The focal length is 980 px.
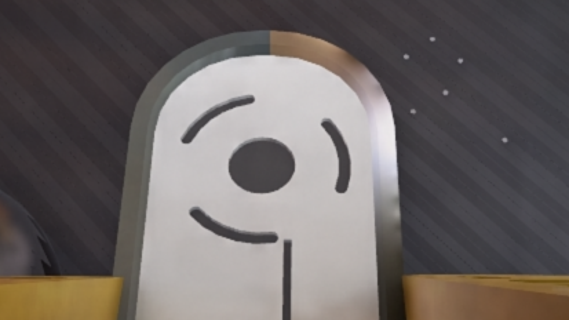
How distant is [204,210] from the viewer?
8.5 cm

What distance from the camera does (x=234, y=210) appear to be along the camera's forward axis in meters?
0.085

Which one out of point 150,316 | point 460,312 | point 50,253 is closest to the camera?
point 460,312

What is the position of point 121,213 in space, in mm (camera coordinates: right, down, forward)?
(-14, 5, 84)

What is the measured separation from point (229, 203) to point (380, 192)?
0.013 metres

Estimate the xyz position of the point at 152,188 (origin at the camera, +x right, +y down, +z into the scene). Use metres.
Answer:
(-0.012, 0.002, 0.086)

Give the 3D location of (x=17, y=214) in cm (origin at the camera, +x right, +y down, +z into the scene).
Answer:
(-2.7, 0.6, 10.1)

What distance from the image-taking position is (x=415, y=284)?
74 millimetres

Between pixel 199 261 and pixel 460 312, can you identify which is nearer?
pixel 460 312

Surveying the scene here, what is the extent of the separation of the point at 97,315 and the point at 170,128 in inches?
0.87

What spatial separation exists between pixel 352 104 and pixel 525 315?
5.0 centimetres

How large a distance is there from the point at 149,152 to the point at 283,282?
0.69 inches

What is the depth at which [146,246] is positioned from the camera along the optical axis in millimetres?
83

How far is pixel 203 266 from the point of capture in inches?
3.22

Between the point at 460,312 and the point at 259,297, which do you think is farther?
the point at 259,297

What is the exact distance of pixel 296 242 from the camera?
0.083 meters

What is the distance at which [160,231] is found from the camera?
0.274 ft

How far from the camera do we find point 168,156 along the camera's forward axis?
0.088m

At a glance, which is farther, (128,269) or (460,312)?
(128,269)

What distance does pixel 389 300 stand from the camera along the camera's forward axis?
7.9 cm

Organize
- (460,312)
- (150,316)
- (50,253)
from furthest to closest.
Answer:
(50,253)
(150,316)
(460,312)
